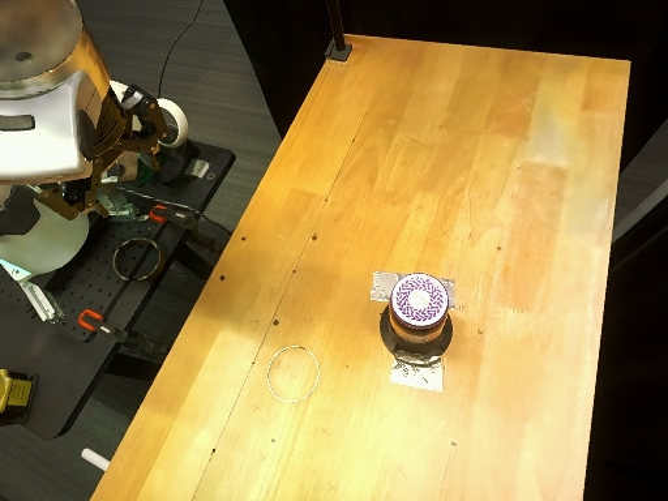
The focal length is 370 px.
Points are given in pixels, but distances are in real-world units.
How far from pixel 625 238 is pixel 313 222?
1.09 m

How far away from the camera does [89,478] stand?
4.474 feet

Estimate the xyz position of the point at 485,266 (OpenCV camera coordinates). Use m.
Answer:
(0.235, 0.025, 0.570)

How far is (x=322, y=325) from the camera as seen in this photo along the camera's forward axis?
574mm

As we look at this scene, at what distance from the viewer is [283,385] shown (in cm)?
54.5

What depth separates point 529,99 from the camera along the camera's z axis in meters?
0.69

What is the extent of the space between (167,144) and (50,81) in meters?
0.55

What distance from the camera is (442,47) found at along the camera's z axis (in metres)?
0.79

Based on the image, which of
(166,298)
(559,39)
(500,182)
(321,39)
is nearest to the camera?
(500,182)

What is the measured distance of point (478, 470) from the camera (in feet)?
1.51

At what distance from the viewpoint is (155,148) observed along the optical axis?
1.341 feet

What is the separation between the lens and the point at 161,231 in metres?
0.72

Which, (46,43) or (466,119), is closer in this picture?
(46,43)

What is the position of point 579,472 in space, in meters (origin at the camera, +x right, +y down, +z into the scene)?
(0.295, 0.266, 0.442)

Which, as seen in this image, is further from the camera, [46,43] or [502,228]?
[502,228]

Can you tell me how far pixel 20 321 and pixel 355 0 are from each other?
942 millimetres

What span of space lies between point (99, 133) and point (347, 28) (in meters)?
0.76
